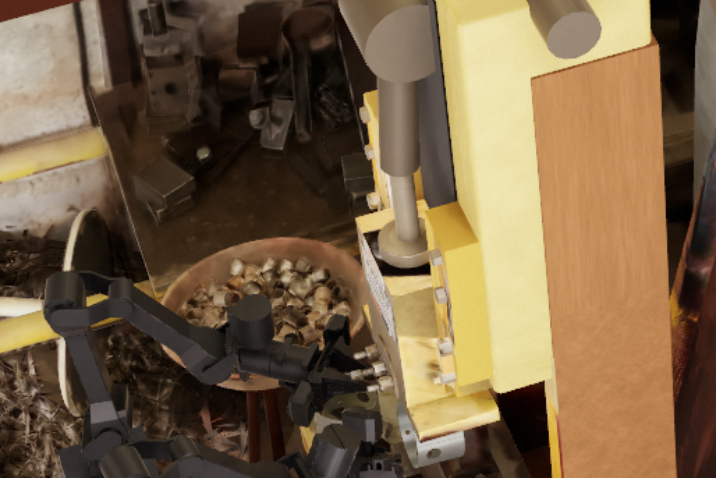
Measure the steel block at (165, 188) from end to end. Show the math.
Real span ≈ 11.0 cm
Edge pixels: (147, 164), (182, 210)
Span in the image = sqrt((182 - 147)^2 + (210 - 164)^2) = 58 px
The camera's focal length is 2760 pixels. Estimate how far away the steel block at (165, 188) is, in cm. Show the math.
Depth = focal length * real span / span in the image = 2760 * 11.0 / 58 = 523.4 cm
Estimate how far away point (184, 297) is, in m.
4.710
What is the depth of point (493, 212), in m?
3.615
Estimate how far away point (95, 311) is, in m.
4.036
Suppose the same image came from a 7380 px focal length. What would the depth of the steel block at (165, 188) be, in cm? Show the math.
Depth = focal length * real span / span in the image = 7380 * 11.0 / 58 = 1399.7 cm
